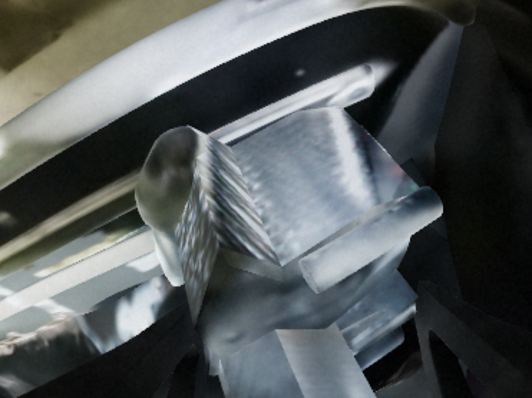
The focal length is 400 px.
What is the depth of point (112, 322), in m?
0.205
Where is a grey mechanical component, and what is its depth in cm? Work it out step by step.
Position in the image: (263, 222)
Edges: (189, 305), (438, 197)
Span in pixels = sqrt((438 - 189)^2 + (305 - 197)^2) = 271 px
Actual span ≈ 5.8 cm
Depth = focal length * actual span / span in pixels = 400 * 5.8 / 271 = 8.6 cm
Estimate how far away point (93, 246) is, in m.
0.159
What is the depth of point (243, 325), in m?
0.083
